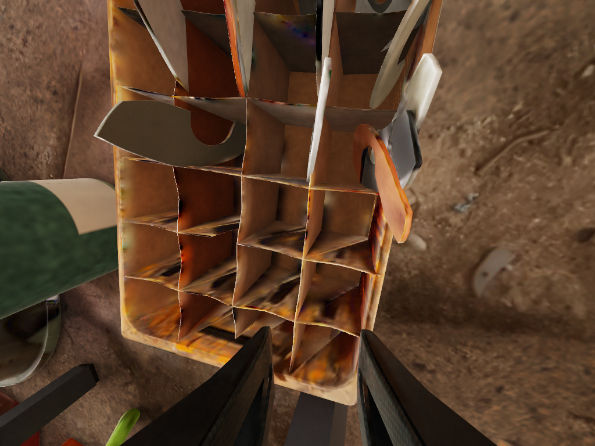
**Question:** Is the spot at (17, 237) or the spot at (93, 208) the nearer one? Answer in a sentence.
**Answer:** The closer one is the spot at (17, 237).

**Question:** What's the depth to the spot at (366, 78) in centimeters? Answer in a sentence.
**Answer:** It's 26.1 centimeters away.

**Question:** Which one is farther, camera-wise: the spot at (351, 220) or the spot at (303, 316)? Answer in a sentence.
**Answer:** That's the spot at (351, 220).

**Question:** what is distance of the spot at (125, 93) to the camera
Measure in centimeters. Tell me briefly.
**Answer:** Depth: 21.7 centimeters.

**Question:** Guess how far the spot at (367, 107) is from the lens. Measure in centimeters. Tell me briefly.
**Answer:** About 26.6 centimeters.

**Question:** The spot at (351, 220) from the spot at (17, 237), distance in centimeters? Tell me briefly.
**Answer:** Around 35.3 centimeters, point to point.

